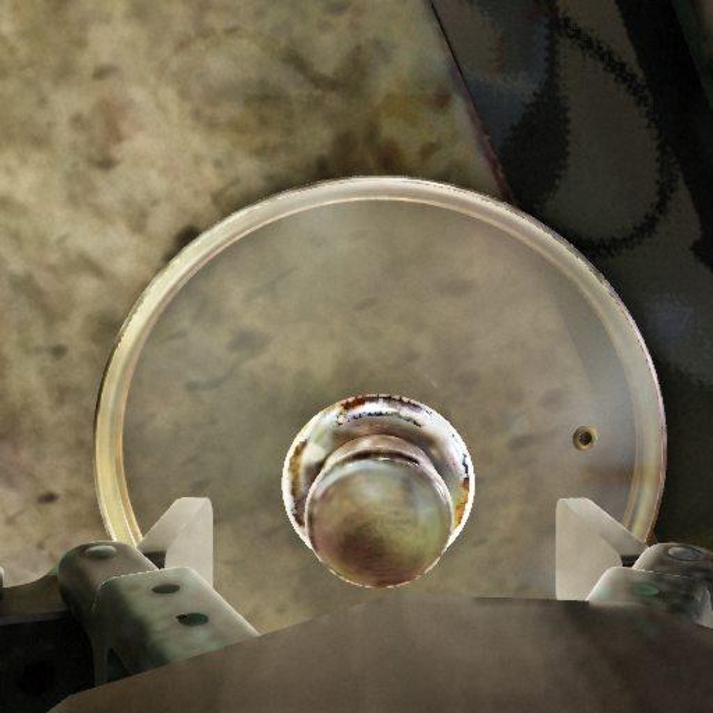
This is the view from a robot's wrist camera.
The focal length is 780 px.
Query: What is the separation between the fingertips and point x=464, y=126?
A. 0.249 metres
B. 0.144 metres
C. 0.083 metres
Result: B
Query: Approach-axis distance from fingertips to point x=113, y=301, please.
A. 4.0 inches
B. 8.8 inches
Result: A
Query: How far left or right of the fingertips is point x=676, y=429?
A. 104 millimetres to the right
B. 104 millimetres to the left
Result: A
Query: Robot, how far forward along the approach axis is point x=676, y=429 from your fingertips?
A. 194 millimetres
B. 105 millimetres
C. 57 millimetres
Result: B
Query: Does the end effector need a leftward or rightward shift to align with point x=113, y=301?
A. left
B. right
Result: A
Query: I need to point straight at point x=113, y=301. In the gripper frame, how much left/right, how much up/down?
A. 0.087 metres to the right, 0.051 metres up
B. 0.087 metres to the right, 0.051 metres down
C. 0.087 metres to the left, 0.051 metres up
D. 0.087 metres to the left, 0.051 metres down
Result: C
